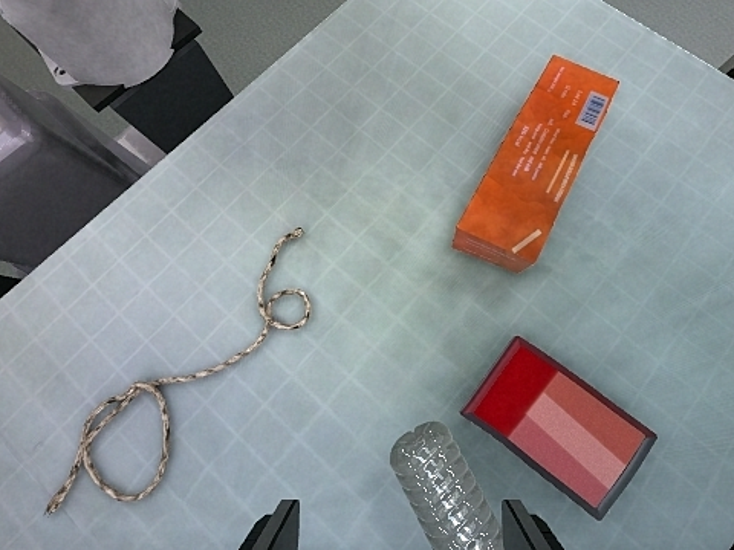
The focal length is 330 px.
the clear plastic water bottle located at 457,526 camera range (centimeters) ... 25.7
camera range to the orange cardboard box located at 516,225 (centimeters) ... 32.3
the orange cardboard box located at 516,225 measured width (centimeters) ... 8.1
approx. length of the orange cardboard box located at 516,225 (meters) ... 0.237
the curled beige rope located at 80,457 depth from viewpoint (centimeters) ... 32.2
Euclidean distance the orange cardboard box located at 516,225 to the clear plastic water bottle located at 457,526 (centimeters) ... 26.3
